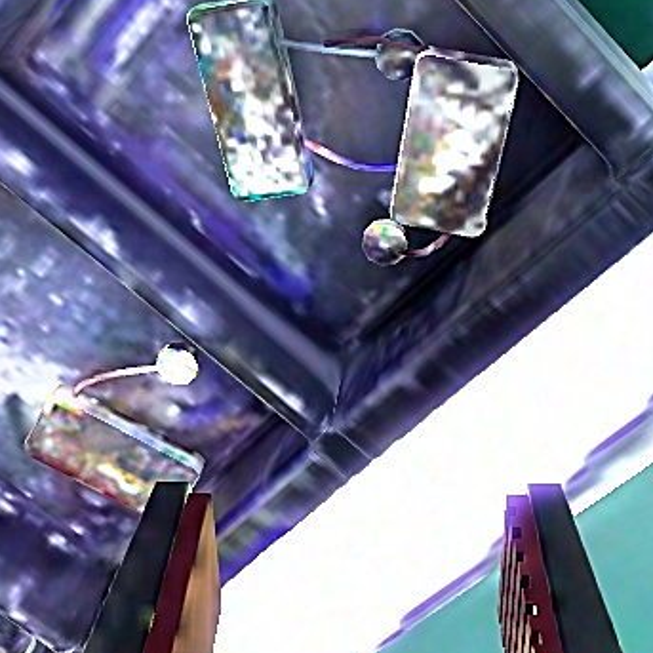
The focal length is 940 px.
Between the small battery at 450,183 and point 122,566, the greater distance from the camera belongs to the small battery at 450,183.
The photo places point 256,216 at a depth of 156 millimetres.
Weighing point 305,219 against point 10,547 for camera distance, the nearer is point 305,219.
